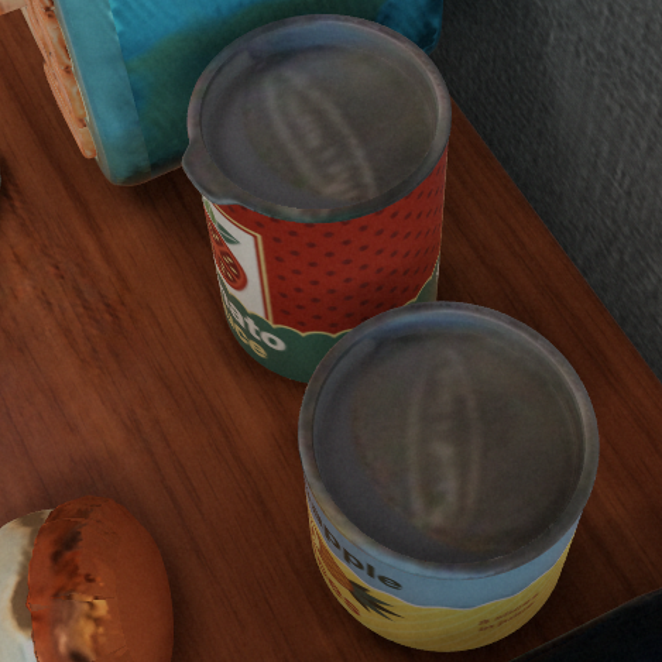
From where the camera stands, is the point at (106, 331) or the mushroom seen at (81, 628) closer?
The mushroom seen at (81, 628).
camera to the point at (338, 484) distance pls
11.4 inches.
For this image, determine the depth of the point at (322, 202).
11.6 inches.
